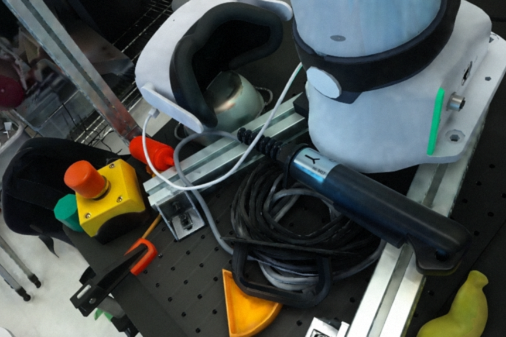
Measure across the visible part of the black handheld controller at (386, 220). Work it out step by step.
True size ≈ 18.9 cm
Edges: (280, 165), (462, 260)
Apparent size = √((462 - 280)² + (260 - 165)²) = 205 px
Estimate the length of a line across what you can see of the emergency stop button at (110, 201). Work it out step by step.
True size ≈ 9.3 cm
Edges: (99, 169), (123, 235)
Apparent size = √((123 - 99)² + (235 - 169)²) = 70 px
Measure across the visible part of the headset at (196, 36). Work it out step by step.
True size ≈ 11.0 cm
Edges: (170, 15), (237, 68)
Apparent size = √((237 - 170)² + (68 - 15)²) = 85 px
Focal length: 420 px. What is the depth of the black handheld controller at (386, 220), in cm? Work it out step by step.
Distance = focal length · true size / apparent size = 420 · 18.9 / 205 = 38.7 cm
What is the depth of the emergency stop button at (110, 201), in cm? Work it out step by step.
Distance = focal length · true size / apparent size = 420 · 9.3 / 70 = 55.8 cm
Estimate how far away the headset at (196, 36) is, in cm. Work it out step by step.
Distance = focal length · true size / apparent size = 420 · 11.0 / 85 = 54.4 cm
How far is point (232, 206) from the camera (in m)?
0.50
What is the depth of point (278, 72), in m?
0.63
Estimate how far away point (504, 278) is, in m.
0.39
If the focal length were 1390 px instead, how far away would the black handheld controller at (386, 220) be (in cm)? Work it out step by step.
Distance = focal length · true size / apparent size = 1390 · 18.9 / 205 = 128.2 cm
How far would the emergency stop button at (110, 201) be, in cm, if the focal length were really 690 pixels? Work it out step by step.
Distance = focal length · true size / apparent size = 690 · 9.3 / 70 = 91.7 cm
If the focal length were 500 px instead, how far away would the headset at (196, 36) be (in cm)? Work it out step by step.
Distance = focal length · true size / apparent size = 500 · 11.0 / 85 = 64.7 cm
